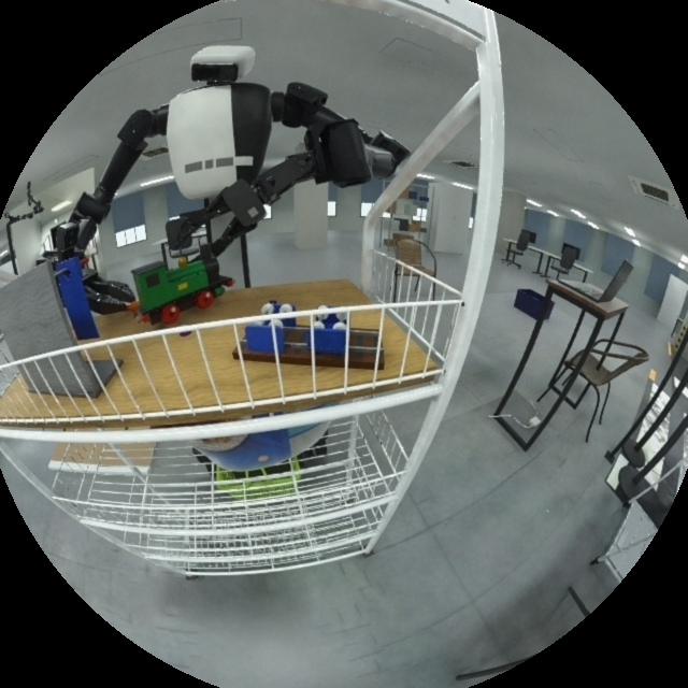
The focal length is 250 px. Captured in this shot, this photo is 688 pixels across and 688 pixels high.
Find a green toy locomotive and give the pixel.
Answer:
[147,276]

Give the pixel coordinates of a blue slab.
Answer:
(73,306)

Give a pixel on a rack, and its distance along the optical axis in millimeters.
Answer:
[490,189], 144 millimeters

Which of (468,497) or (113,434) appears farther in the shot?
(468,497)

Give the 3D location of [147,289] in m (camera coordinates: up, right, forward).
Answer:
(0.071, -0.258, 0.256)

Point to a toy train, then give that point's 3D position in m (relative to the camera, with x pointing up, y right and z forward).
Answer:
[159, 312], at (0.045, -0.262, 0.290)

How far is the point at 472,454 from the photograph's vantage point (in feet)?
3.75

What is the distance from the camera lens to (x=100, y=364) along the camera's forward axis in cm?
20.5

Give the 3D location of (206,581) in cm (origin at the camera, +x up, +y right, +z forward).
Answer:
(-91.1, -52.7, 55.3)

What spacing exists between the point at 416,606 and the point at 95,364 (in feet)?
3.73

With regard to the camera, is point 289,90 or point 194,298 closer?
point 194,298

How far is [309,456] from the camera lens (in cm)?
115.3

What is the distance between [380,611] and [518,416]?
1.40 meters

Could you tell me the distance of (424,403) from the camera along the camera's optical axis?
1.49 metres

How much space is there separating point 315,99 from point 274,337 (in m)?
0.71

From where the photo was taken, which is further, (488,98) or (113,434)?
(113,434)

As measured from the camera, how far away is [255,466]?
31.6cm

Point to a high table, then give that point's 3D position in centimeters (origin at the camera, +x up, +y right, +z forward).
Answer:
(554, 286), at (26.7, 97.6, 86.2)

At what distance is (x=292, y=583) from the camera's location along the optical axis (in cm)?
61.7

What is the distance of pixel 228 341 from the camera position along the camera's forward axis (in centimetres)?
27.5

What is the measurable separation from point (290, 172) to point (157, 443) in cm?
149.4

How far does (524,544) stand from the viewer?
2.156 feet
